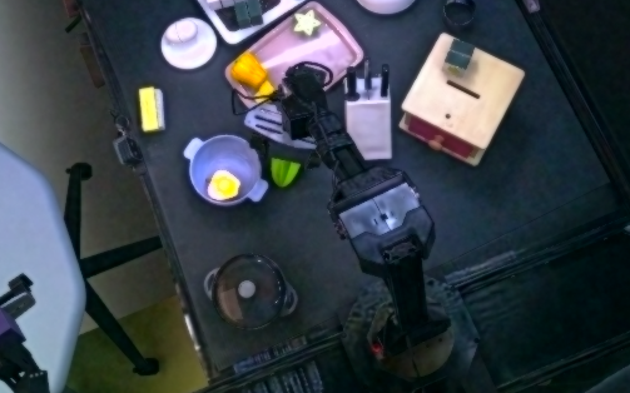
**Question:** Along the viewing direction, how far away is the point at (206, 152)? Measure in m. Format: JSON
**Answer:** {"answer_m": 1.38}

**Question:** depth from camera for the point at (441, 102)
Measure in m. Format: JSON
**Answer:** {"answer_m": 1.30}

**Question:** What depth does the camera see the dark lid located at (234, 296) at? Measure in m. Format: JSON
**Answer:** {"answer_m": 1.28}

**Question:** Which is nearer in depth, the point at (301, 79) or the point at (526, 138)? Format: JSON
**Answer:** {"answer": "point at (301, 79)"}

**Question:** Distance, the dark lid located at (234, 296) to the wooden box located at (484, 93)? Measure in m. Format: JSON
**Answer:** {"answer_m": 0.51}

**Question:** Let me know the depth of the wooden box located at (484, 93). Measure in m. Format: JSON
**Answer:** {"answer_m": 1.30}

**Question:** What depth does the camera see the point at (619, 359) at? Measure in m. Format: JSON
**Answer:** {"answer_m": 1.44}

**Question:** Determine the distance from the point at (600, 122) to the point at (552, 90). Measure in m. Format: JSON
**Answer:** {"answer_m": 0.10}

